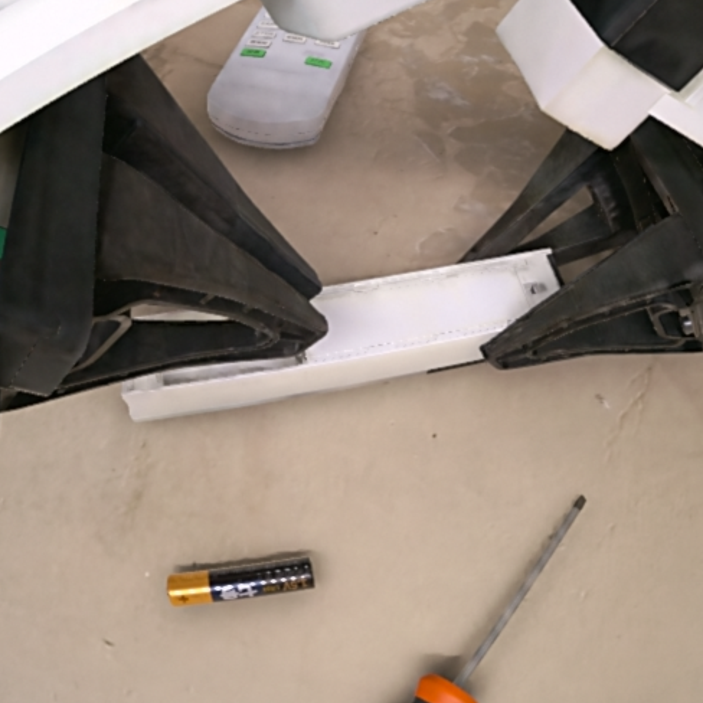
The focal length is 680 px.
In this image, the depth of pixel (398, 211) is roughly 26.6 cm.
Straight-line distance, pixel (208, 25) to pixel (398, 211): 16.4 cm.
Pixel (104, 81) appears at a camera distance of 10.8 cm.
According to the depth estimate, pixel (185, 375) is 22.0 cm from the camera.
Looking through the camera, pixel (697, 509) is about 20.7 cm away.
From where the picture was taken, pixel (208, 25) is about 32.8 cm away.
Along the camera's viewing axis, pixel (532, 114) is 29.4 cm out.
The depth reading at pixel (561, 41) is 12.5 cm.
